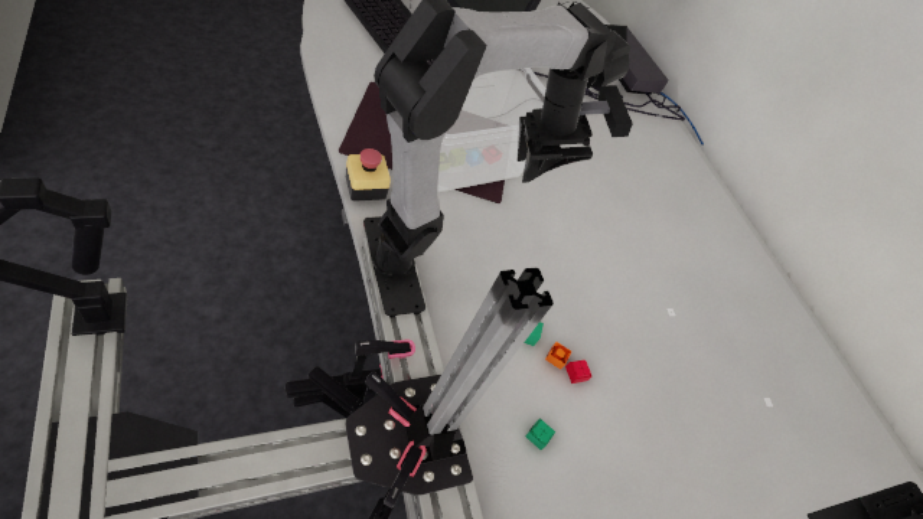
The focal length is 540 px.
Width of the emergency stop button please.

about 3.1 inches

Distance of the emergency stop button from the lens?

about 39.6 inches

